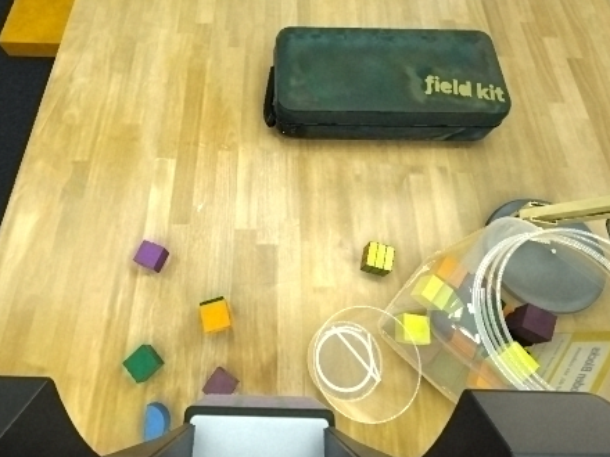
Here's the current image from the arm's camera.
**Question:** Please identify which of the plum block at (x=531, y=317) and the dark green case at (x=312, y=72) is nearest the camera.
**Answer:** The plum block.

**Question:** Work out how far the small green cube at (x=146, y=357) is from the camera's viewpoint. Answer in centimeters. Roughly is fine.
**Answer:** Roughly 36cm.

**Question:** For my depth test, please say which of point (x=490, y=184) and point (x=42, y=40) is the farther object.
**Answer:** Point (x=42, y=40).

